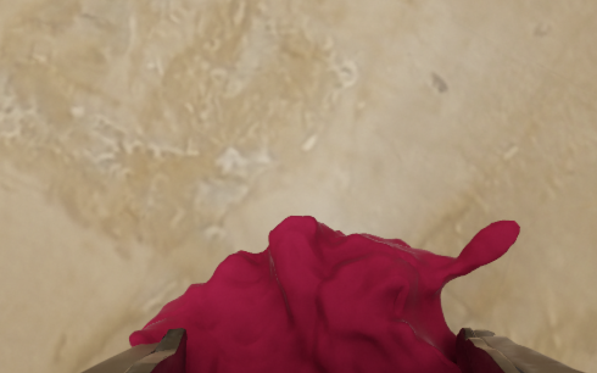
Between point (416, 179) and point (185, 311), the nearer to the camera turns out to be point (185, 311).
Point (350, 295) appears at a camera distance of 138 mm.
The distance between the lens and point (279, 351) is 142 mm.
The vector from point (156, 154) to point (185, 311) has a length of 91 mm.
